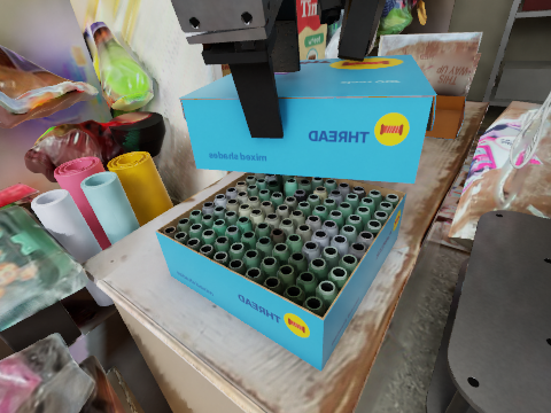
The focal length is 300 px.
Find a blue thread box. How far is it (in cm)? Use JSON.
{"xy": [295, 329], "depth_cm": 22.5}
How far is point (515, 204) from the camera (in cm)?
79.3
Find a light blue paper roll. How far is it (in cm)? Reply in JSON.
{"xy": [114, 223], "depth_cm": 39.9}
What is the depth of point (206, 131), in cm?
25.7
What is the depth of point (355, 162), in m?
0.23
